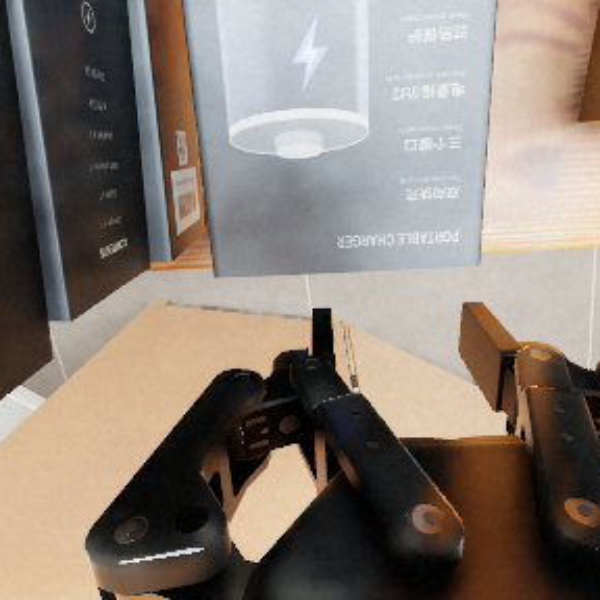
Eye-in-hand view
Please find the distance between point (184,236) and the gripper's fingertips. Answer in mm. roughly 93 millimetres
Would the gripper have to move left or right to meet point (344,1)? Left, that's it.
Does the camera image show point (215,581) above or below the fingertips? In the camera image, point (215,581) is below the fingertips.
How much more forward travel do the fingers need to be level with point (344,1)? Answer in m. I'd say 0.015 metres.
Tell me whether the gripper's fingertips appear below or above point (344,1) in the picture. In the picture, the gripper's fingertips are below point (344,1).
